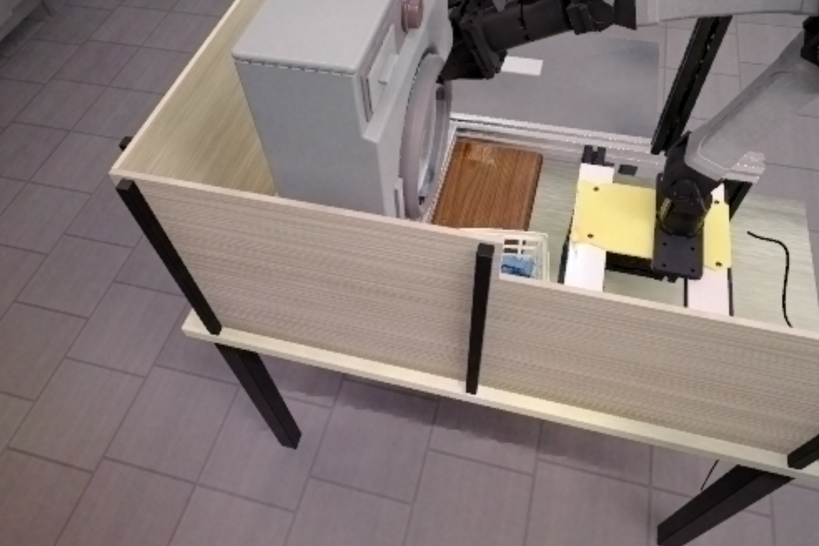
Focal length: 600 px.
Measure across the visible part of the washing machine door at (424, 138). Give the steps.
Physical size ≈ 23.6 cm
Edges: (413, 219), (436, 55)
Size in pixels = √((436 - 413)² + (219 - 55)²) = 166 px
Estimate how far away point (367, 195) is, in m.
0.775
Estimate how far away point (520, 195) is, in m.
1.130
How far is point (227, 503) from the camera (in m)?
1.675
